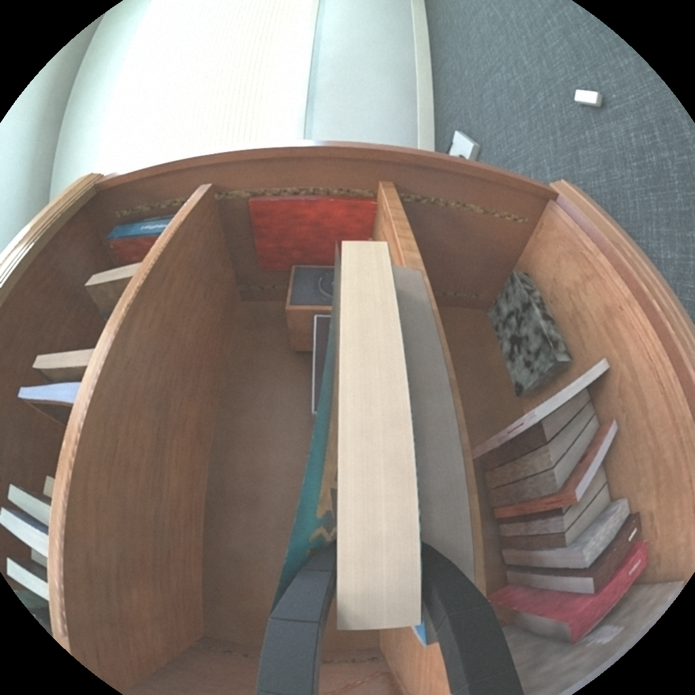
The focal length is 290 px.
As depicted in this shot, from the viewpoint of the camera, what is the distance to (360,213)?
455 millimetres

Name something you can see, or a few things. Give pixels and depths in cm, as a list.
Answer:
- red book [525, 610]: 20.1 cm
- paperback book [370, 478]: 9.5 cm
- dark brown book [551, 579]: 22.2 cm
- white block [460, 139]: 85.2 cm
- mottled gray-green book [518, 326]: 50.1 cm

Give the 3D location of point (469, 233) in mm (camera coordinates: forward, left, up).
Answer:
(503, -243, 227)

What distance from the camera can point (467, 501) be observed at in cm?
12.8

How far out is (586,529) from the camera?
0.24m

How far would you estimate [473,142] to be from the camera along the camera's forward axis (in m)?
0.78

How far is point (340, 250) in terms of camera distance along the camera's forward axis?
0.52 m

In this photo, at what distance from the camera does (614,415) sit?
0.941 feet

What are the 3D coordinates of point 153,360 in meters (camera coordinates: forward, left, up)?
(0.284, 0.230, -0.016)

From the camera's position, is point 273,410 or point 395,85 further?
point 395,85

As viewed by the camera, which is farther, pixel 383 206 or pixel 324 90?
pixel 324 90

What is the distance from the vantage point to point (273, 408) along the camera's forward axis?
1.656 feet

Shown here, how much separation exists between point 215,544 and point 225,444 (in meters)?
0.18

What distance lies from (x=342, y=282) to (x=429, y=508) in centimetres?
12.5

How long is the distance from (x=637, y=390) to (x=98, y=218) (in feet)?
3.30

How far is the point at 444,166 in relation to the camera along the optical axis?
14.73 inches

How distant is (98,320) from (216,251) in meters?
0.34

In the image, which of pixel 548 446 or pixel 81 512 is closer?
pixel 81 512
